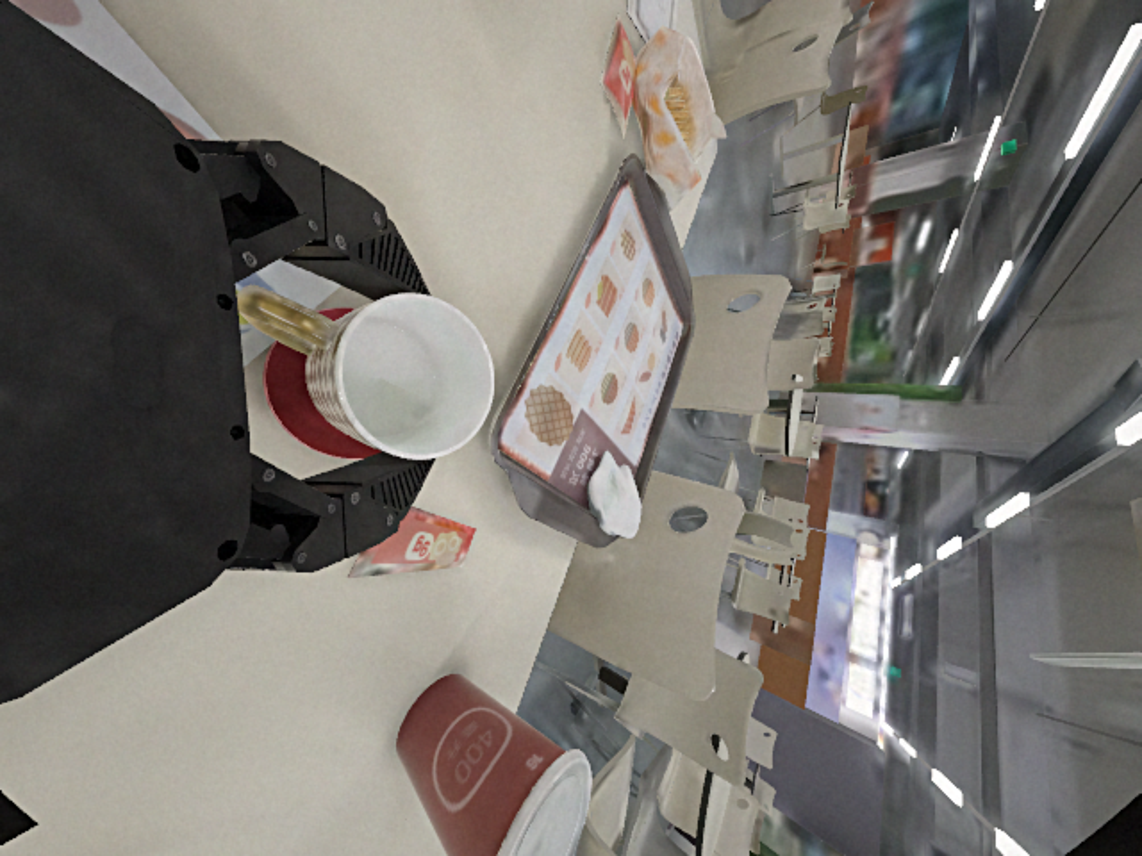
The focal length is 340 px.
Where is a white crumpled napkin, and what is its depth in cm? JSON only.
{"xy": [618, 507], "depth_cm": 39.9}
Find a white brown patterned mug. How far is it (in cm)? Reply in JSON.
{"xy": [427, 366], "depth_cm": 21.9}
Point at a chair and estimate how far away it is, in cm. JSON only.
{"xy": [734, 90], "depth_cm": 109.9}
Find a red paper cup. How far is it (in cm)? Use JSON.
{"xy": [463, 801], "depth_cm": 19.7}
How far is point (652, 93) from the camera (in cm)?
38.9
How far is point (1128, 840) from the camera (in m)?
0.008
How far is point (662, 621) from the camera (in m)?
0.593
